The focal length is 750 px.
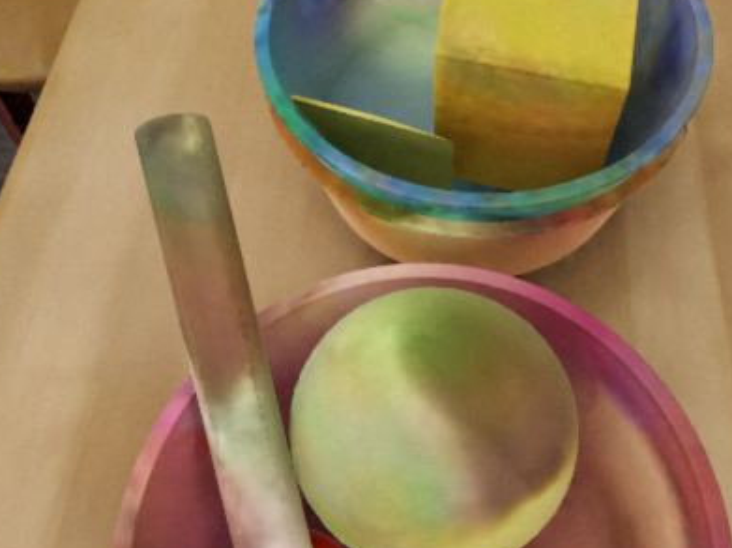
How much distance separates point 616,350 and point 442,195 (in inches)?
2.05

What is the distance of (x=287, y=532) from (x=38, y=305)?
0.410ft

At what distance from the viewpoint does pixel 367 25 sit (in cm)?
24.7

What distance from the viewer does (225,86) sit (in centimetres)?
27.6

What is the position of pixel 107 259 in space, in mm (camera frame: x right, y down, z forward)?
(-82, -5, 244)

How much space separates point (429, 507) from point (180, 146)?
8.6 cm

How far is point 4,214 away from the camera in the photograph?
0.840ft

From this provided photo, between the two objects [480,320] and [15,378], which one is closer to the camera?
[480,320]

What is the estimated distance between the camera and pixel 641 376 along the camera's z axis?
15.8cm

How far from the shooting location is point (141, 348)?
0.750 ft

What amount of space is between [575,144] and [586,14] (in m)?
0.034

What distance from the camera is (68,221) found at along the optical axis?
253 mm

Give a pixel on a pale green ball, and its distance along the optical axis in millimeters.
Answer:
(452,373), 143 millimeters

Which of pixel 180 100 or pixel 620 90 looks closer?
pixel 620 90

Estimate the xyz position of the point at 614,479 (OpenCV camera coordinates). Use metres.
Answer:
(0.061, 0.051, 0.181)

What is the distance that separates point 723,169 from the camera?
241mm

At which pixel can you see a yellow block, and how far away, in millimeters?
(523, 128), 197 millimeters

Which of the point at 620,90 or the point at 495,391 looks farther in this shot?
the point at 620,90

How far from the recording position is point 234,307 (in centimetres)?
15.6
